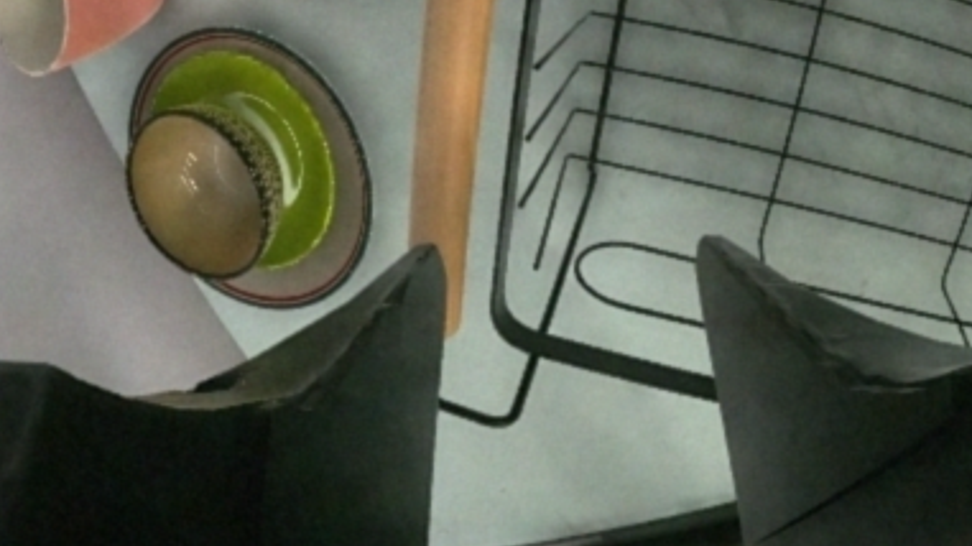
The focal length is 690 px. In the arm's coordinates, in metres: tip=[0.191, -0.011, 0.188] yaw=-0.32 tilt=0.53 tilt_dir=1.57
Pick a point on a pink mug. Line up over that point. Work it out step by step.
Pink mug: pixel (93, 8)
Where the gripper would land: (647, 33)
Gap right in the image ≈ -0.299 m
Gap up in the image ≈ 0.056 m
Image right, in the arm's axes = (cos(yaw), sin(yaw)) = (cos(-0.32), sin(-0.32)) = (0.949, -0.315)
Image up, in the arm's axes = (-sin(yaw), cos(yaw)) = (0.315, 0.949)
Move = gap right × image right + gap up × image up = -0.299 × (0.949, -0.315) + 0.056 × (0.315, 0.949) = (-0.266, 0.147) m
Goal = tip + move = (0.191, -0.011) + (-0.266, 0.147) = (-0.075, 0.136) m
Length of the move = √((-0.266)² + 0.147²) = 0.304 m
Already lined up (within 0.02 m)? 0.304 ≥ 0.02, so no
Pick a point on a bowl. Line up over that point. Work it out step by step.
Bowl: pixel (205, 154)
Where the gripper would land: (647, 33)
Gap right in the image ≈ -0.288 m
Gap up in the image ≈ -0.057 m
Image right, in the arm's axes = (cos(yaw), sin(yaw)) = (cos(-0.32), sin(-0.32)) = (0.949, -0.315)
Image up, in the arm's axes = (-sin(yaw), cos(yaw)) = (0.315, 0.949)
Move = gap right × image right + gap up × image up = -0.288 × (0.949, -0.315) + (-0.057) × (0.315, 0.949) = (-0.291, 0.037) m
Goal = tip + move = (0.191, -0.011) + (-0.291, 0.037) = (-0.100, 0.026) m
Length of the move = √((-0.291)² + 0.037²) = 0.293 m
Already lined up (within 0.02 m)? 0.293 ≥ 0.02, so no
